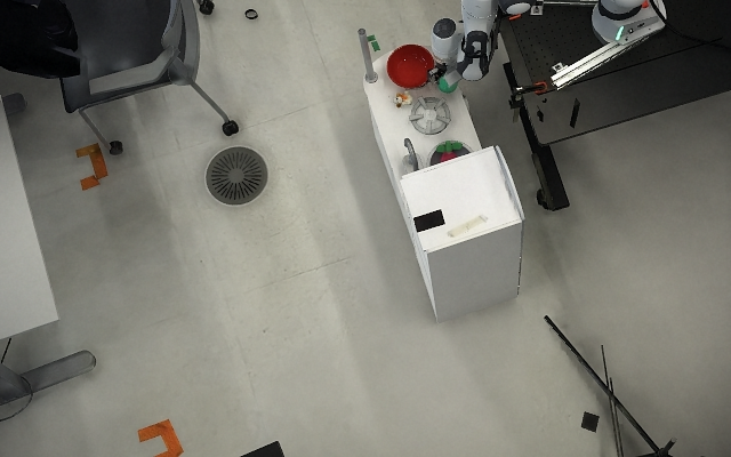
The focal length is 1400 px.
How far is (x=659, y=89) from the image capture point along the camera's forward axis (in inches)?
168.75

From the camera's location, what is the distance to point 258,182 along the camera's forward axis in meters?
5.108

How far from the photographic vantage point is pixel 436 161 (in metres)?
4.649

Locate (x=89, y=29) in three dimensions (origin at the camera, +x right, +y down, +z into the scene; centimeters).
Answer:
(-95.5, -69.0, 484.7)

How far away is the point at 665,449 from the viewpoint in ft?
14.318

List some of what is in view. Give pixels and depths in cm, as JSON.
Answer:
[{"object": "red bowl", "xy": [416, 66], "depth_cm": 468.3}]

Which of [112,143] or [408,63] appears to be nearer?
[408,63]

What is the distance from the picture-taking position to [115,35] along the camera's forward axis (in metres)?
4.829

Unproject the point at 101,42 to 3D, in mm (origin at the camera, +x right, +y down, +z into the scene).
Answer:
(-912, -640, 4826)

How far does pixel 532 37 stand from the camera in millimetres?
4366

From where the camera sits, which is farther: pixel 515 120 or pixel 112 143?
pixel 112 143

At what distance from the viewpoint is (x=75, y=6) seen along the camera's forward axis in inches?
191.99

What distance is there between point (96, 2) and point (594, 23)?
1743 mm

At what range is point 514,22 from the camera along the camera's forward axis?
14.396ft

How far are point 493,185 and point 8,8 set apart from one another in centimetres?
187.5

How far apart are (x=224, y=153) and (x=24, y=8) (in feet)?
2.873

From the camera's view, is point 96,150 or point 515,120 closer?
point 515,120

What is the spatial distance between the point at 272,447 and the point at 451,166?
3.567ft
